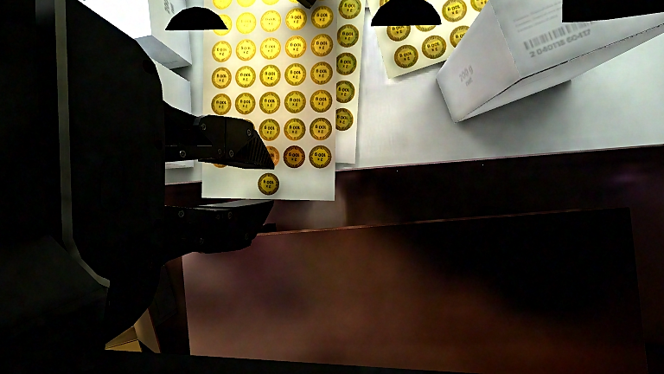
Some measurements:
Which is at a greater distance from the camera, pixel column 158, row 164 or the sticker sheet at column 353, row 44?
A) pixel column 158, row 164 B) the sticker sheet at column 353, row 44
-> B) the sticker sheet at column 353, row 44
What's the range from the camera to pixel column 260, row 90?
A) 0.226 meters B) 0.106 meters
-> A) 0.226 meters
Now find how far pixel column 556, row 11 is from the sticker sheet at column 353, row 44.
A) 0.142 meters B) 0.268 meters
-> A) 0.142 meters
